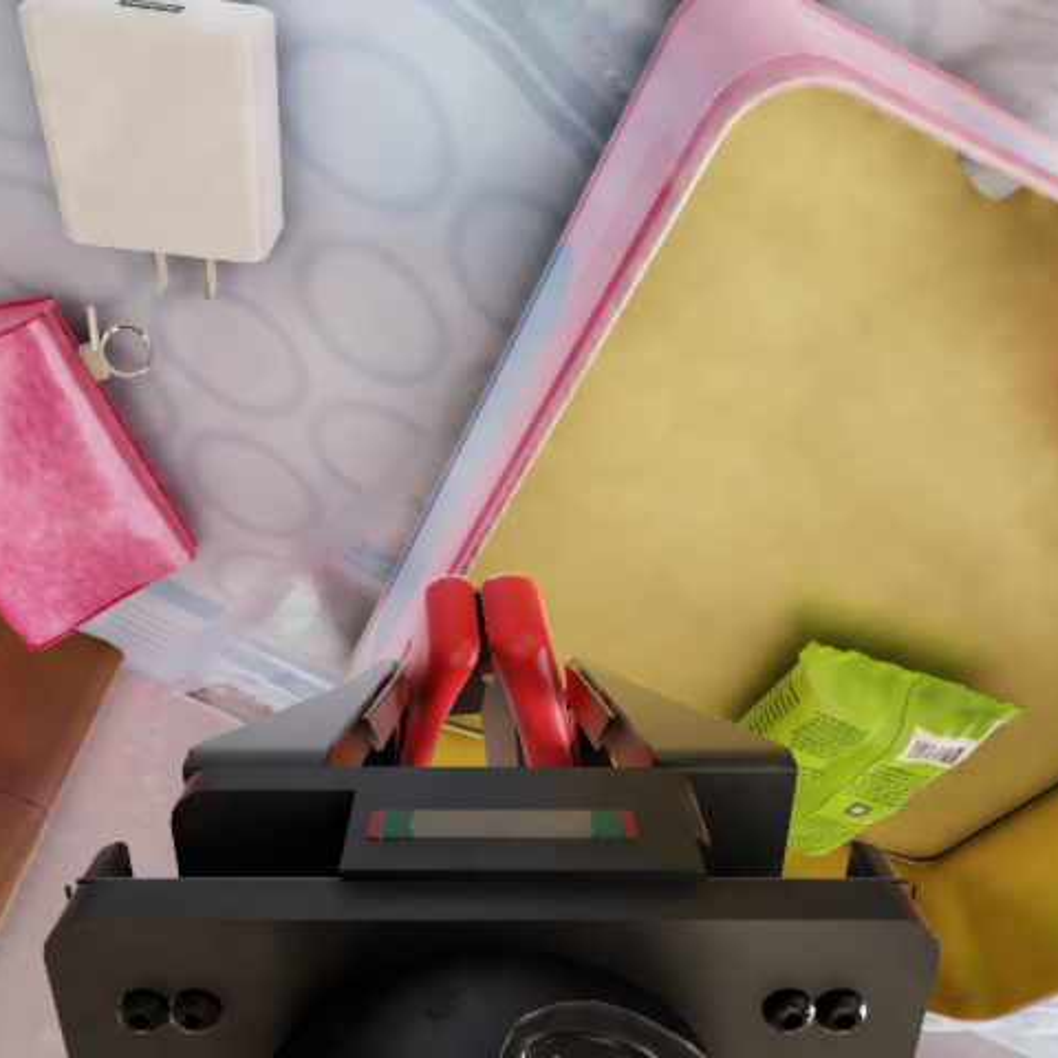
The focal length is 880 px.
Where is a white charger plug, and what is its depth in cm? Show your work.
Pixel: (150, 106)
Opposite edges: (48, 152), (279, 142)
Span in pixels = sqrt((279 - 48)^2 + (152 - 142)^2) = 231 px
Real span ≈ 5.1 cm
Depth = focal length * real span / span in pixels = 880 * 5.1 / 231 = 19.4 cm
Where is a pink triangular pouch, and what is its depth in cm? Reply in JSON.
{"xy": [12, 494], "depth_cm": 24.7}
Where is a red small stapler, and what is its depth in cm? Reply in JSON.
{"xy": [525, 721], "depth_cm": 17.9}
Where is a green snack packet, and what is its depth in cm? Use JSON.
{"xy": [867, 706], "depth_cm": 29.9}
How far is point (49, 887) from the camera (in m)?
0.302
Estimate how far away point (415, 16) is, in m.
0.202
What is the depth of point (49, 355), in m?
0.238
